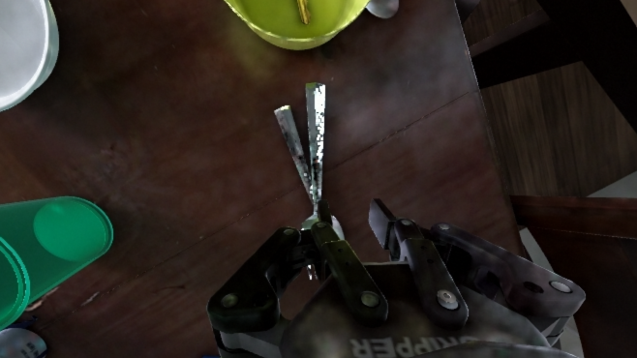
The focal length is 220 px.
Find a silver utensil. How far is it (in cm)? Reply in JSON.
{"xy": [290, 139], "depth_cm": 20.3}
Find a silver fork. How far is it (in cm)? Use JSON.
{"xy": [318, 111], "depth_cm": 20.0}
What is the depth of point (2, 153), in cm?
18.7
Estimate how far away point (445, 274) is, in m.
0.081
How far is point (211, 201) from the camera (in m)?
0.215
